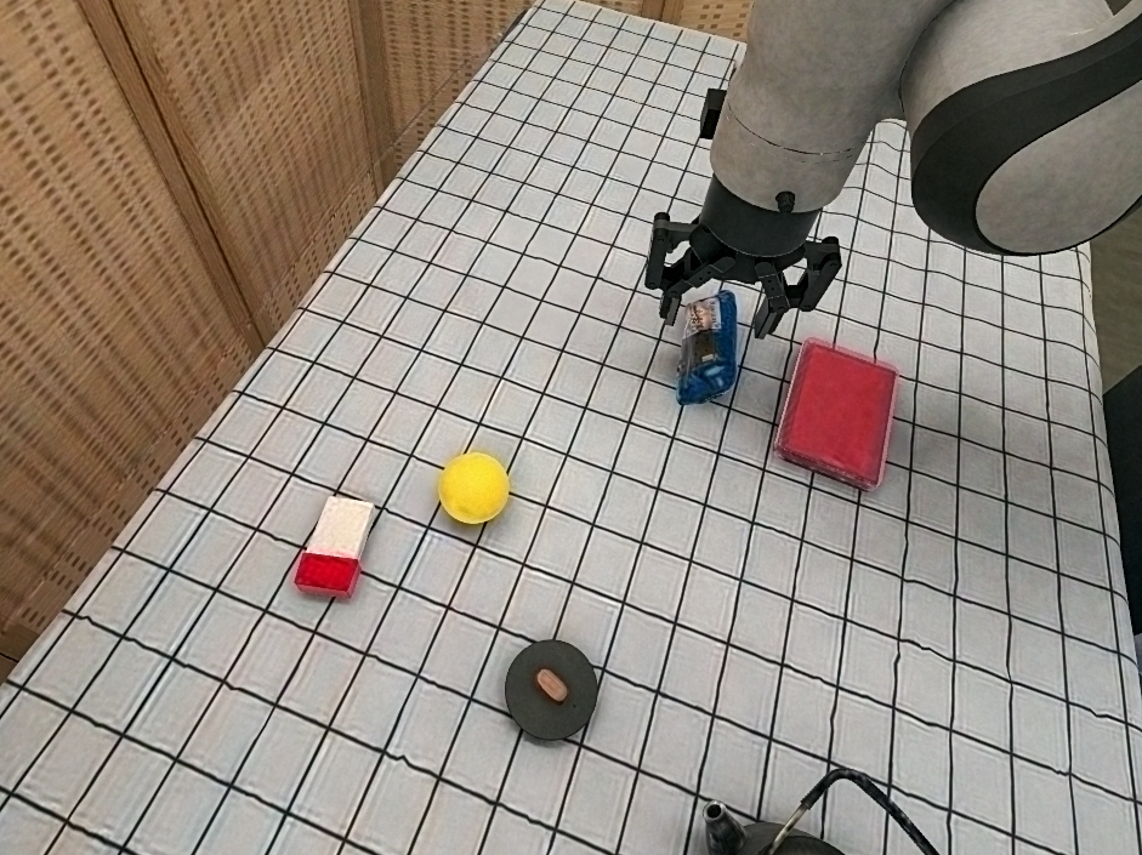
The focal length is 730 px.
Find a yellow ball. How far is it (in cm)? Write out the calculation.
Location: (481, 494)
Edges: (449, 513), (498, 463)
Span in pixels = √((498 − 449)² + (513 − 463)²) = 70 px
Real span ≈ 4.9 cm
Depth = focal length × real span ÷ span in pixels = 730 × 4.9 ÷ 70 = 51.1 cm
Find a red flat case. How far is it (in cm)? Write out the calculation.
Location: (848, 387)
Edges: (785, 399), (890, 428)
Span in pixels = √((890 − 785)² + (428 − 399)²) = 109 px
Real span ≈ 8.7 cm
Depth = focal length × real span ÷ span in pixels = 730 × 8.7 ÷ 109 = 58.3 cm
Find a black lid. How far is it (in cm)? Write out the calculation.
Location: (560, 704)
Edges: (505, 690), (598, 690)
Span in pixels = 598 − 505 = 93 px
Real span ≈ 6.0 cm
Depth = focal length × real span ÷ span in pixels = 730 × 6.0 ÷ 93 = 47.1 cm
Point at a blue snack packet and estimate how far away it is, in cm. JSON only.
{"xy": [714, 366], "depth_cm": 59.9}
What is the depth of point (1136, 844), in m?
0.449
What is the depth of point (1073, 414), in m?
0.638
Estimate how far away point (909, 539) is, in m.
0.559
